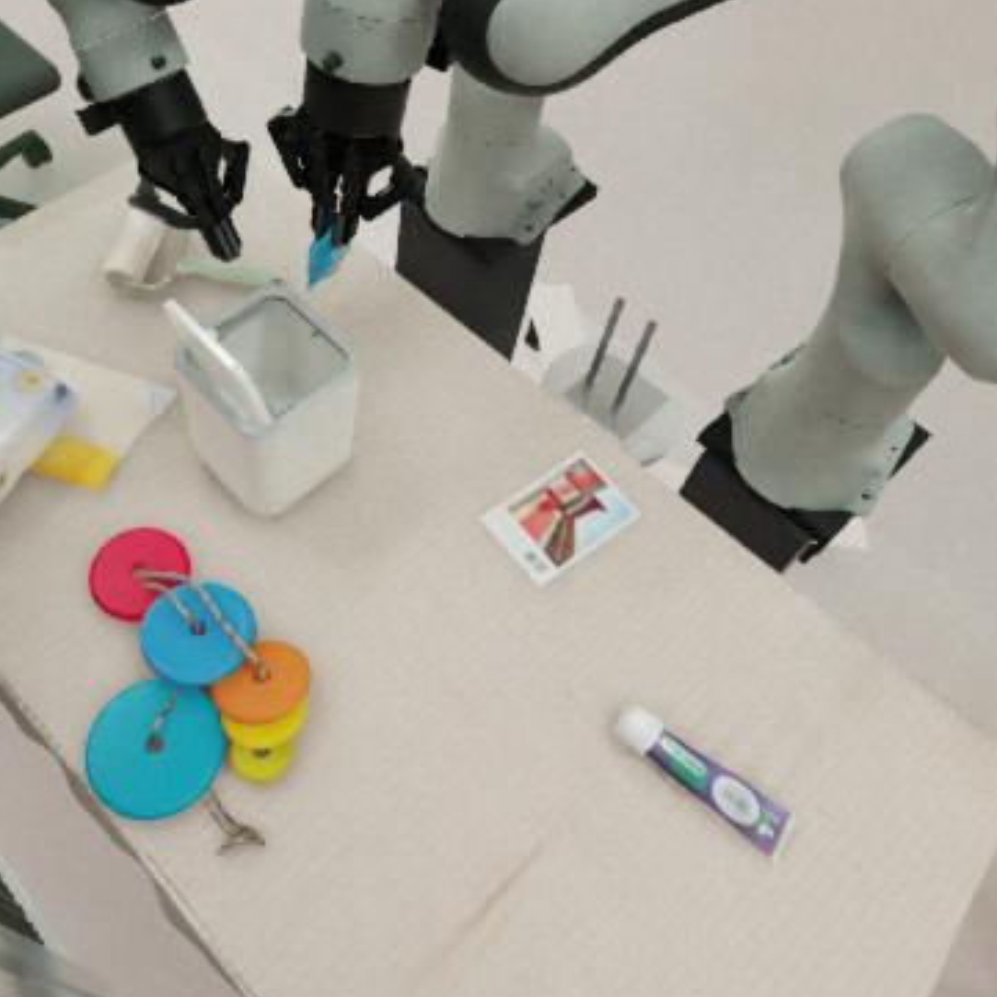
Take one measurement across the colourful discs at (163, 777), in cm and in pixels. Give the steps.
Real size: about 10.3 cm
Opposite edges: (102, 800), (223, 755)
Size in the image = sqrt((223 - 102)^2 + (800 - 755)^2) = 129 px
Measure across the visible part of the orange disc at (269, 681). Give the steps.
Real size: about 8.7 cm
Opposite edges: (229, 720), (302, 651)
Size in the image = sqrt((302 - 229)^2 + (720 - 651)^2) = 100 px
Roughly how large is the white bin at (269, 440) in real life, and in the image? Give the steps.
Real size: about 21.5 cm
Opposite edges: (256, 293), (289, 505)
Size in the image = sqrt((289 - 256)^2 + (505 - 293)^2) = 215 px
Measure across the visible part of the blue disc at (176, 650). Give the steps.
Real size: about 6.8 cm
Opposite edges: (152, 669), (214, 621)
Size in the image = sqrt((214 - 152)^2 + (669 - 621)^2) = 78 px
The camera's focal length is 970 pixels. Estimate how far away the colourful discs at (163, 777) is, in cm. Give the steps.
Distance from the camera = focal length * real size / size in the image = 970 * 10.3 / 129 = 77.4 cm
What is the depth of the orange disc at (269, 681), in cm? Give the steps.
Distance from the camera = focal length * real size / size in the image = 970 * 8.7 / 100 = 84.4 cm
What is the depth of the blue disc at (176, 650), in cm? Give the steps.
Distance from the camera = focal length * real size / size in the image = 970 * 6.8 / 78 = 84.6 cm
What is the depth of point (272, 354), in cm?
103.2
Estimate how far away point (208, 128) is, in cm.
88.5
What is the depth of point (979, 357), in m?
0.728
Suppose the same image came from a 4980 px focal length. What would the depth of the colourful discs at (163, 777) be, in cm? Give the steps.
Distance from the camera = focal length * real size / size in the image = 4980 * 10.3 / 129 = 397.6 cm
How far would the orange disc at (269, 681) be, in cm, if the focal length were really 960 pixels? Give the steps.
Distance from the camera = focal length * real size / size in the image = 960 * 8.7 / 100 = 83.5 cm
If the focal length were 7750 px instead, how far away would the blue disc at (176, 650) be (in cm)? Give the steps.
Distance from the camera = focal length * real size / size in the image = 7750 * 6.8 / 78 = 675.6 cm
